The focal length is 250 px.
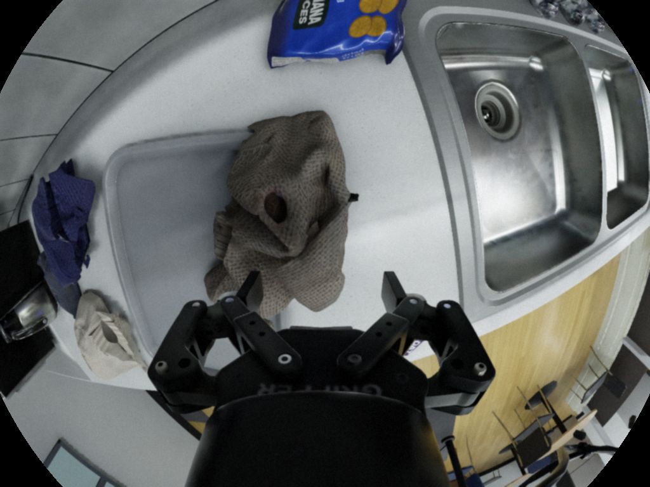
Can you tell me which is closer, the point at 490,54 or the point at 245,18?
the point at 245,18

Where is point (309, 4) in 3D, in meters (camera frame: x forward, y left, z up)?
(0.173, 0.016, 0.252)

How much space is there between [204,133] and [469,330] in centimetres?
32.7

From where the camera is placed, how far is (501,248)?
41.9 centimetres

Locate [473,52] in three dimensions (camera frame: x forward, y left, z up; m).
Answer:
(0.291, -0.268, 0.345)

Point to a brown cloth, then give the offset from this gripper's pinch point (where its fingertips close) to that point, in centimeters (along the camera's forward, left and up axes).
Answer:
(298,153), offset (4.9, 2.5, 11.3)

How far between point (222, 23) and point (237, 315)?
1.145 ft

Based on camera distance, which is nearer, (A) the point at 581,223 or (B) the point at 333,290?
(B) the point at 333,290

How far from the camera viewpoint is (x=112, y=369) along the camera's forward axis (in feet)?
1.076

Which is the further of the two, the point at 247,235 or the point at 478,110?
the point at 478,110

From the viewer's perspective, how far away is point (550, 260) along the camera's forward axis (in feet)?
1.084

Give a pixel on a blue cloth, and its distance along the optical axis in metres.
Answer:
(53, 211), 0.210 metres

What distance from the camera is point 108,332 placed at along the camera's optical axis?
1.149 feet

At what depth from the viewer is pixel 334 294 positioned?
0.257m

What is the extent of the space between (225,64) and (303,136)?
150mm

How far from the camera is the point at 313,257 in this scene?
229mm

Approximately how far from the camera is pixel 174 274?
32.6 cm

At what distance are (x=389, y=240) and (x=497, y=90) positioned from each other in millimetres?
394

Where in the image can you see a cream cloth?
(116,345)

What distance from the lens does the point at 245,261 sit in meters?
0.257
